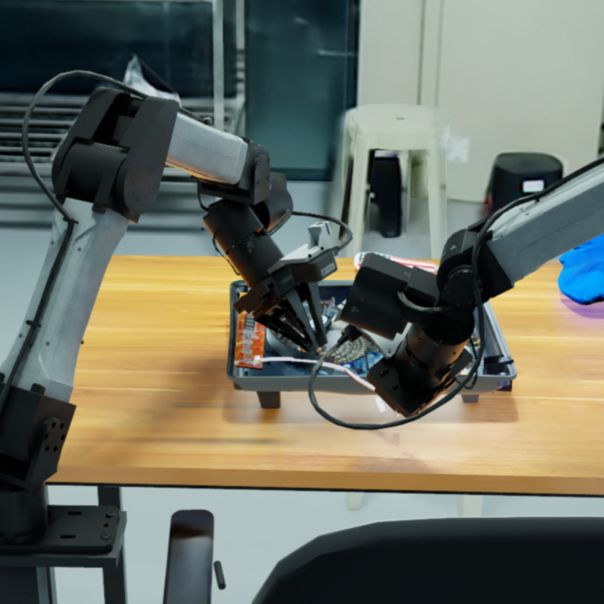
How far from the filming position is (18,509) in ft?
4.092

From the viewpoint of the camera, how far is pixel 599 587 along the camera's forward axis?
89.0 cm

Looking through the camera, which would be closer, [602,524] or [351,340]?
[602,524]

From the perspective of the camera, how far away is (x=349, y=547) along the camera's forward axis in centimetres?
88.1

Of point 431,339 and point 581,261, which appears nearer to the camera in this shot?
point 431,339

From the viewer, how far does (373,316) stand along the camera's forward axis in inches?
49.35

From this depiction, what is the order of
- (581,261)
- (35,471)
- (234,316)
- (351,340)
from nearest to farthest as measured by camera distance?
1. (35,471)
2. (351,340)
3. (234,316)
4. (581,261)

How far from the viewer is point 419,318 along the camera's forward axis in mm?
1248

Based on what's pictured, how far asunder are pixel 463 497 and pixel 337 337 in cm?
91.8

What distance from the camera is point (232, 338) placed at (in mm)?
1582

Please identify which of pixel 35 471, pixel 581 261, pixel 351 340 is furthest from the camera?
pixel 581 261

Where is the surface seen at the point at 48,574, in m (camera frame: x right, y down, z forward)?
(-0.304, 0.326, 1.536)

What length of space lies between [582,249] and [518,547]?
42.77 inches

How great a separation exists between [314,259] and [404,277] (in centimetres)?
23.3

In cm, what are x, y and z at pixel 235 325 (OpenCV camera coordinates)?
(-8.4, 3.0, 161.6)

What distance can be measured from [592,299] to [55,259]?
0.820 meters

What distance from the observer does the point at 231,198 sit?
151.1 cm

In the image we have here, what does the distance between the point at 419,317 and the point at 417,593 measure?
0.408 m

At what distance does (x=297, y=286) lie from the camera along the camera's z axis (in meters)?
1.537

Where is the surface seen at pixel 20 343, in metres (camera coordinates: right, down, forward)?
(-0.276, 0.041, 1.256)

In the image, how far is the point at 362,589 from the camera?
2.900 ft

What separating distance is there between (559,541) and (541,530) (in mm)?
14
